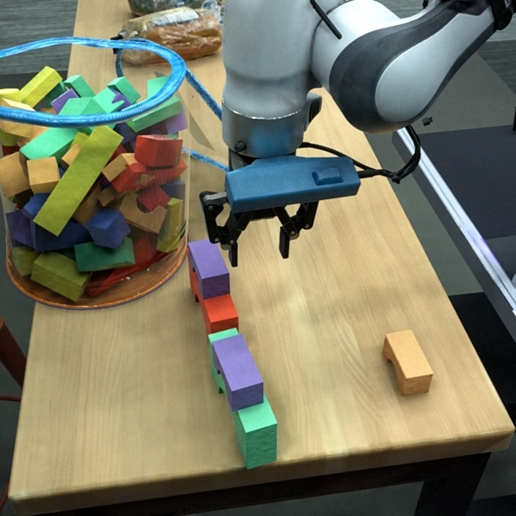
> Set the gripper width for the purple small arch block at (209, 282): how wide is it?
4.0 centimeters.
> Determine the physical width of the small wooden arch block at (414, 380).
4.0 centimeters.
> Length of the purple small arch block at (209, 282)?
8.3 centimeters.
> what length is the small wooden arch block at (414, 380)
8.4 centimeters.
